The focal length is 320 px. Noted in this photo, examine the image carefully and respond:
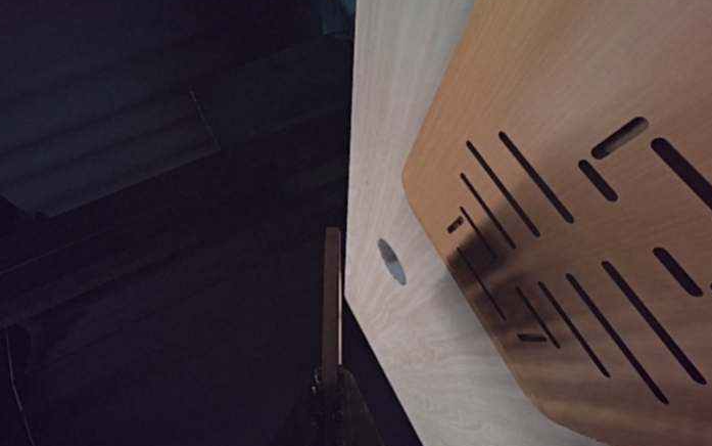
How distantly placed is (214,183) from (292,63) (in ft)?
2.275

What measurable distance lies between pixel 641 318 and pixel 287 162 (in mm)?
1747

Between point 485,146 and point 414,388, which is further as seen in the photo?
point 414,388

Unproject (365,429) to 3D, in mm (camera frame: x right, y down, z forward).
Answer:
(2, 40, 64)

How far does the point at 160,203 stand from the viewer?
1.509 m

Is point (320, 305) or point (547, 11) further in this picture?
point (320, 305)

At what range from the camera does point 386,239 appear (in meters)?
0.293

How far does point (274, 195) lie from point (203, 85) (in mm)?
611

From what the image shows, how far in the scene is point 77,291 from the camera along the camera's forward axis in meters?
1.508

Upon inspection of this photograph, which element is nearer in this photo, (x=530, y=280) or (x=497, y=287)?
(x=530, y=280)

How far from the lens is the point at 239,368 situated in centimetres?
158.3

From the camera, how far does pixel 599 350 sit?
109mm

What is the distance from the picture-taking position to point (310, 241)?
174.8 centimetres

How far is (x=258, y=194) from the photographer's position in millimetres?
1704

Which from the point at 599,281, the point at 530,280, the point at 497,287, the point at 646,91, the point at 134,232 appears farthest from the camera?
the point at 134,232

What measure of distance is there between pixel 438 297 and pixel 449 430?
265 mm

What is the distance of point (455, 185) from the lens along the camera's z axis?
14.0 cm

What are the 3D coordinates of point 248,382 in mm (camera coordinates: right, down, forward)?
(-524, 771, 1573)

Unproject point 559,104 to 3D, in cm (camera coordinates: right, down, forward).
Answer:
(5.0, -2.9, 8.2)

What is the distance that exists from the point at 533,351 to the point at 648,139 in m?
0.105

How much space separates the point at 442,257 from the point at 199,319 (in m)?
1.684

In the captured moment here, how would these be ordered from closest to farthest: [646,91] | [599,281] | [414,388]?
[646,91]
[599,281]
[414,388]

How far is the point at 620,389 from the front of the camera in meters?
0.108
